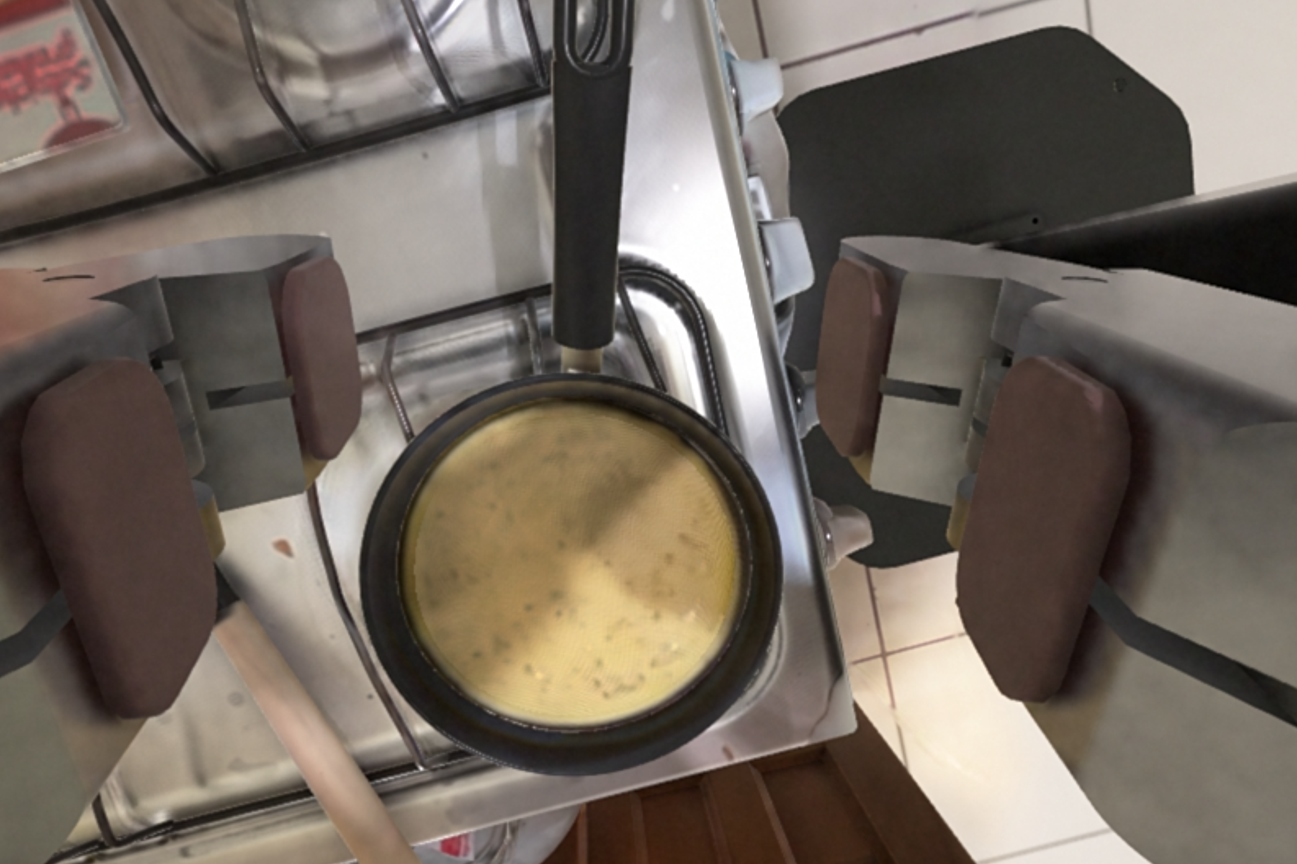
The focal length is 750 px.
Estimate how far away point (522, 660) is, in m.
0.269
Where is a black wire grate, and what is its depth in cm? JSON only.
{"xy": [463, 110], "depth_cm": 26.5}
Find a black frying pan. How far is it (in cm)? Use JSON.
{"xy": [596, 108], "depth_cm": 18.3}
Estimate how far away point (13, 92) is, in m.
0.228
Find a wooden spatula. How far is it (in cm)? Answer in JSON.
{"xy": [313, 755], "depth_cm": 30.5}
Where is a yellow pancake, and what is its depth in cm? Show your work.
Position in the image: (638, 568)
Endpoints: (451, 686), (695, 442)
Apparent size = √((695 − 451)² + (686 − 442)²) = 345 px
Real size ≈ 12.2 cm
Depth = focal length × real size ÷ apparent size = 750 × 12.2 ÷ 345 = 26.5 cm
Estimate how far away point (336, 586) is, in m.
0.275
